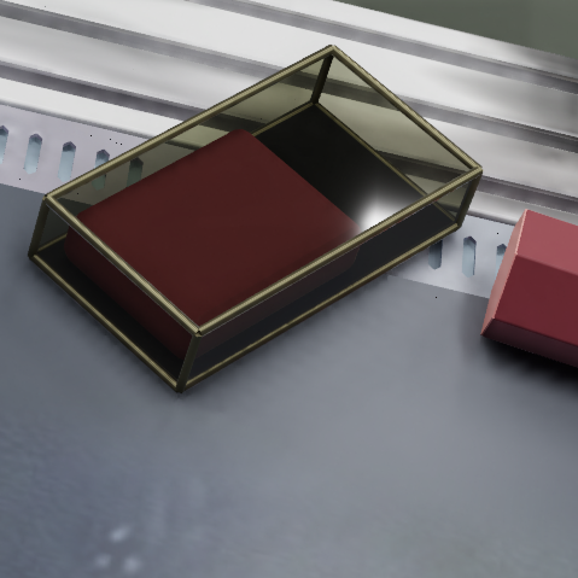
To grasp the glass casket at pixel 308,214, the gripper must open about 74 mm.
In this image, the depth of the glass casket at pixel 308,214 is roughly 1050 mm.
